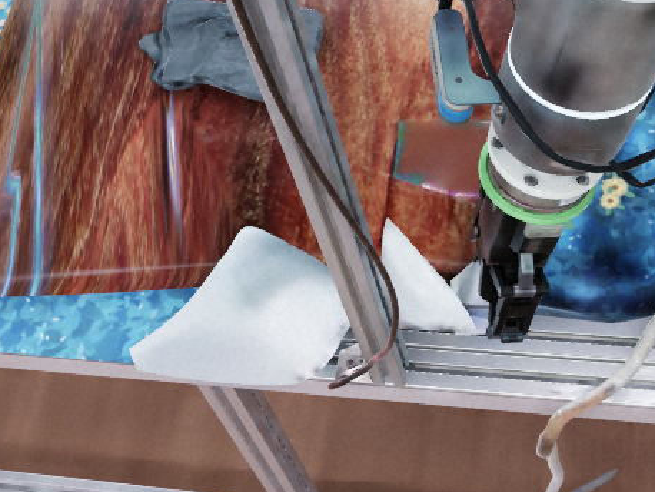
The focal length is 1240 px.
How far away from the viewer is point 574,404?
1.072 m

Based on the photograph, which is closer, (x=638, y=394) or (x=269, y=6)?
(x=269, y=6)

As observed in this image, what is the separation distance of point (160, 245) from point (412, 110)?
0.291m

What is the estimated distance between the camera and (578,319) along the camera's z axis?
1.068m

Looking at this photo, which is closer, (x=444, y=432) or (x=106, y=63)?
(x=106, y=63)

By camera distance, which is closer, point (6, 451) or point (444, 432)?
point (444, 432)

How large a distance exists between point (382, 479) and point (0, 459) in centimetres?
61.9

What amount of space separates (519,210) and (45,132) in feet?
2.090

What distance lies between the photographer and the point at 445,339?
113.6 cm

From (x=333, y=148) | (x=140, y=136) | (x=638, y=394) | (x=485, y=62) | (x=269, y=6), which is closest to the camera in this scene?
(x=269, y=6)

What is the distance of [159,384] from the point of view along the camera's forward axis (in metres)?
2.023

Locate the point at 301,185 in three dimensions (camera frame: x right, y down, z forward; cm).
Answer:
(-1.8, -4.1, 84.1)

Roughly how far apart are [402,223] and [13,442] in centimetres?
105.0

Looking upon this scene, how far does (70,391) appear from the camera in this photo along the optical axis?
6.712 ft

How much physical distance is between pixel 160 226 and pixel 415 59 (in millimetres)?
320

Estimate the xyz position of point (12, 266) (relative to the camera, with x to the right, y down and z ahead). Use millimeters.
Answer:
(-318, 21, 1265)

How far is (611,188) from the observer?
1185mm

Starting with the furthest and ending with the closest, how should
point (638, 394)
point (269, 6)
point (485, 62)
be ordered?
point (638, 394), point (485, 62), point (269, 6)

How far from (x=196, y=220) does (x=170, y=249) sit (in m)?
0.039

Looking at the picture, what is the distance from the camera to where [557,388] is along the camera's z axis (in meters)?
1.092

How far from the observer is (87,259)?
125.3cm

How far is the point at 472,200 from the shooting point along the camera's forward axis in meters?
1.206

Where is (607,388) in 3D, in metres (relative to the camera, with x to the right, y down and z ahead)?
(0.242, 0.123, 1.065)
